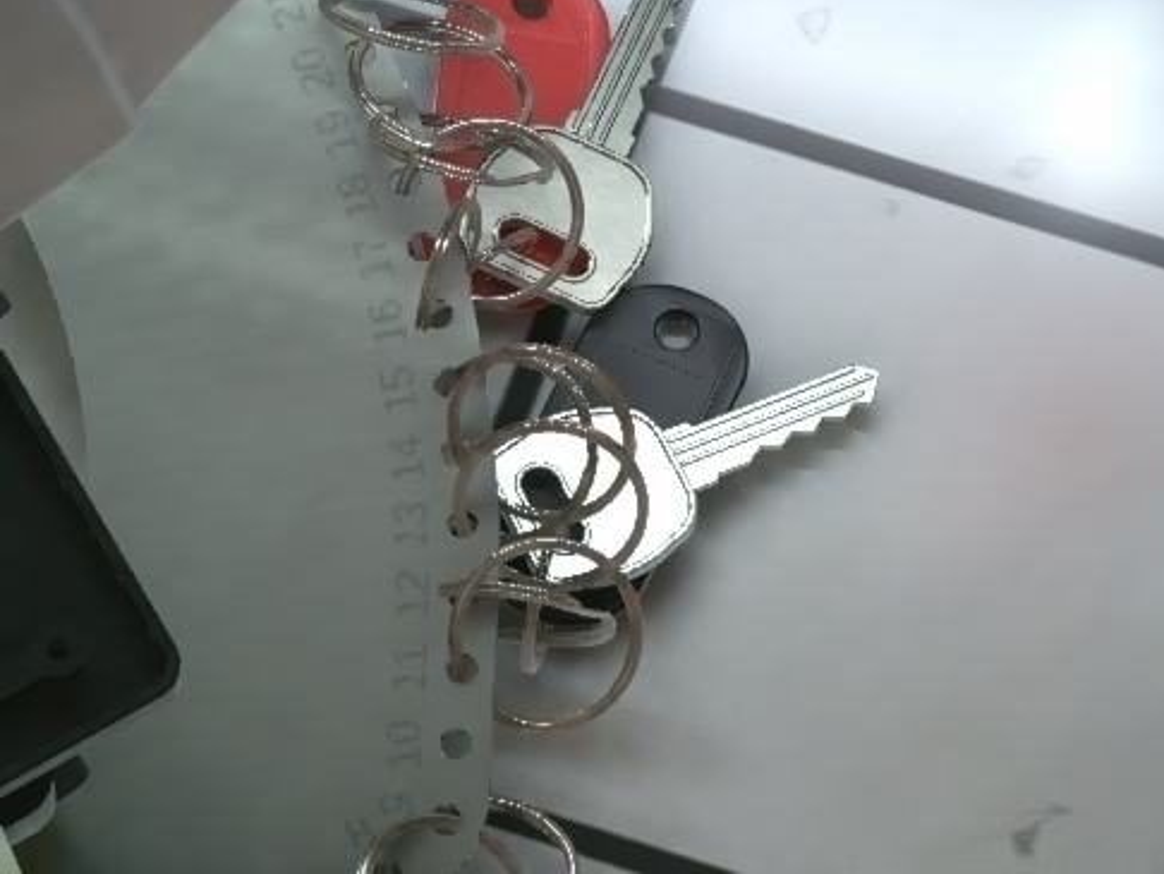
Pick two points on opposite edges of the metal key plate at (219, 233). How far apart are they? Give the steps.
Physical span ≈ 6.8 cm
Edge pixels: (77, 377), (615, 385)
Span in pixels = √((615 - 77)² + (385 - 377)²) = 538 px
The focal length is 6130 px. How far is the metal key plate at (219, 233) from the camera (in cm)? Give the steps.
Distance = focal length · physical span / span in pixels = 6130 · 6.8 / 538 = 77.5 cm
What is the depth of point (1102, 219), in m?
0.79
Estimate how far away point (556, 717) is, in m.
0.76
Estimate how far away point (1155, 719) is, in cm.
76.4
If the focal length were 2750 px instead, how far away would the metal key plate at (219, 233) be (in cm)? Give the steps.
Distance = focal length · physical span / span in pixels = 2750 · 6.8 / 538 = 34.8 cm
